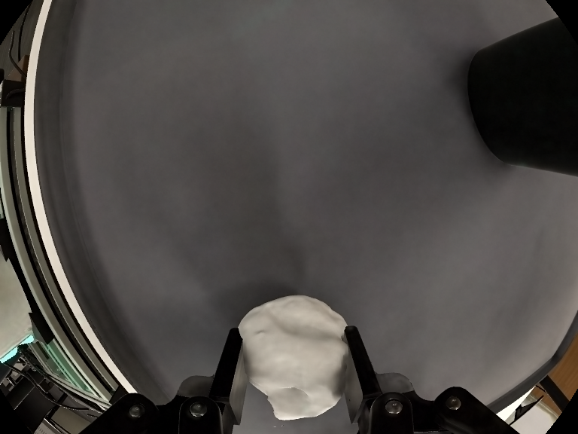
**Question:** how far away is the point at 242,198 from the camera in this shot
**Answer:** roughly 4.0 inches

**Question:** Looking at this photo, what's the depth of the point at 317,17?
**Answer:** roughly 3.1 inches

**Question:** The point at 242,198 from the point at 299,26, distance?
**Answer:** roughly 3.4 inches

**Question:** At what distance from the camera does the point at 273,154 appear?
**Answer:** roughly 3.8 inches

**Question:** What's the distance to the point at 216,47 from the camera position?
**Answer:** roughly 3.3 inches

